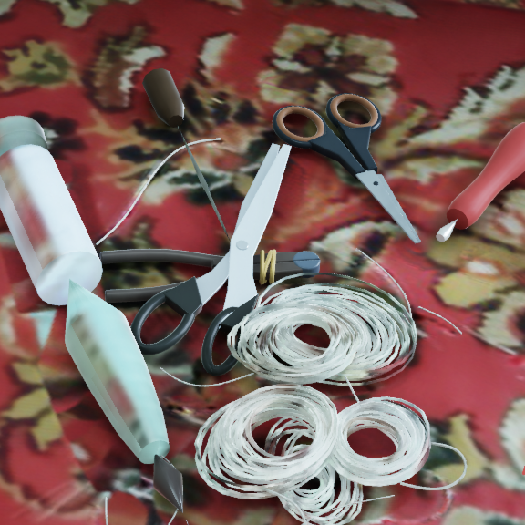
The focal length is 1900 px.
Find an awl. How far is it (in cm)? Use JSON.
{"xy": [161, 92], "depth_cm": 95.5}
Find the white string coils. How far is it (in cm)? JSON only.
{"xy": [276, 314], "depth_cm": 82.6}
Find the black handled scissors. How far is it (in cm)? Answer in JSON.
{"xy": [190, 294], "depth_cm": 84.9}
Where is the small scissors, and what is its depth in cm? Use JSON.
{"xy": [356, 137], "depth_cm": 94.6}
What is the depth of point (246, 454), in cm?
76.7
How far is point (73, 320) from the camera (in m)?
0.817
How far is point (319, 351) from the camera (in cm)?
82.8
